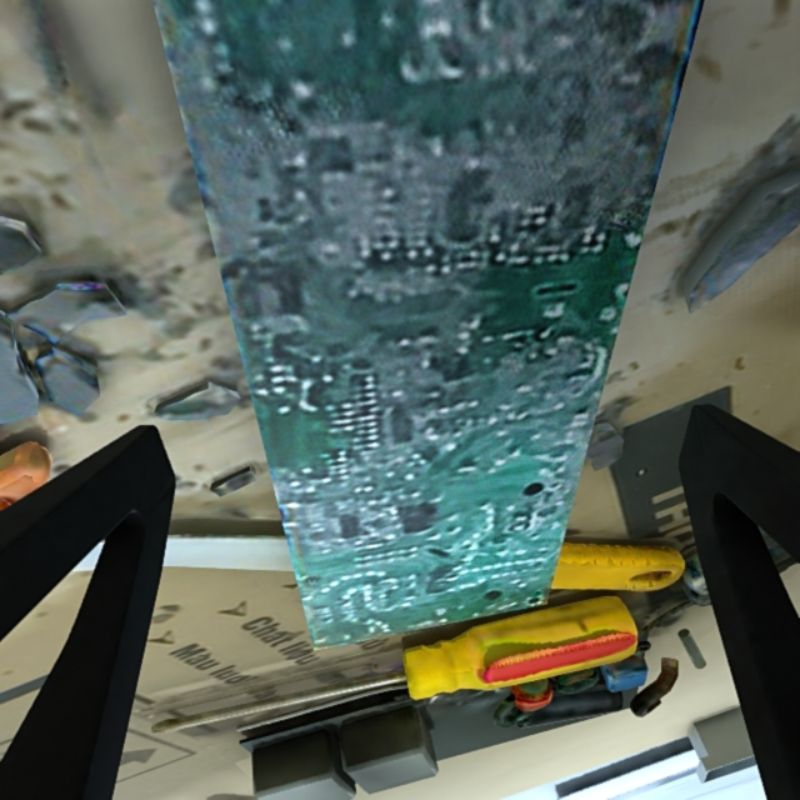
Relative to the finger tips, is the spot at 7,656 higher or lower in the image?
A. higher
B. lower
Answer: B.
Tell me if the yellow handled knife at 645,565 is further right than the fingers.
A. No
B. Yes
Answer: B.
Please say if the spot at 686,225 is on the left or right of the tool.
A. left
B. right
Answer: B.
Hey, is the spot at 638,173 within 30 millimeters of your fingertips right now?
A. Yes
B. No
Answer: B.
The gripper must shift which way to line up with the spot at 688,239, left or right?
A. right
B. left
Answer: A.
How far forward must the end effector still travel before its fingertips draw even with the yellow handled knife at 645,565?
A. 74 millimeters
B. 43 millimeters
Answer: A.
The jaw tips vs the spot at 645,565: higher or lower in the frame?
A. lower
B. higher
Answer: B.
